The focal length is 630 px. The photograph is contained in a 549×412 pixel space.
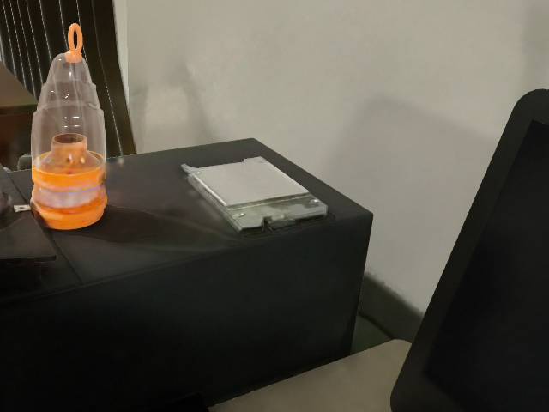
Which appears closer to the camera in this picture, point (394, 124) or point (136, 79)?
point (394, 124)

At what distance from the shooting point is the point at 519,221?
39.7 centimetres

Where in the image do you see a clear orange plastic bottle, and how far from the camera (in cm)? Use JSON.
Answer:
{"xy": [66, 94], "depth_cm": 42.8}

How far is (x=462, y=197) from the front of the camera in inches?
22.94

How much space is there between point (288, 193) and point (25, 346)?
235 millimetres

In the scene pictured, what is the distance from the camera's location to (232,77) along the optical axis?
2.864 feet

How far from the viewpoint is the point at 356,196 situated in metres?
0.705

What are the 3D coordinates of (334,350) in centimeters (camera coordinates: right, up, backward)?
(5.6, -13.4, -58.1)

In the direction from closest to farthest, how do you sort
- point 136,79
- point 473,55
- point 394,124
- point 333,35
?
point 473,55
point 394,124
point 333,35
point 136,79

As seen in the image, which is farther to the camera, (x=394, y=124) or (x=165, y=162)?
(x=394, y=124)

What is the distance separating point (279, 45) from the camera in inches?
30.28

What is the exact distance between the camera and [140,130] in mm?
1175

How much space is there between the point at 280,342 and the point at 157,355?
116mm

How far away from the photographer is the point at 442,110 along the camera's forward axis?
0.583 m

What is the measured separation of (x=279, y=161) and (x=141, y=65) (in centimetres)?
58.8

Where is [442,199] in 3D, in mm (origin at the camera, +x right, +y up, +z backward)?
(162, 6, -603)

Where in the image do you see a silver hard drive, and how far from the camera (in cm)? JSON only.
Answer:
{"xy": [267, 202], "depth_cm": 51.3}

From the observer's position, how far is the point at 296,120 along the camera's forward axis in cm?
77.0

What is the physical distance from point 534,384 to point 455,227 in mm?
228
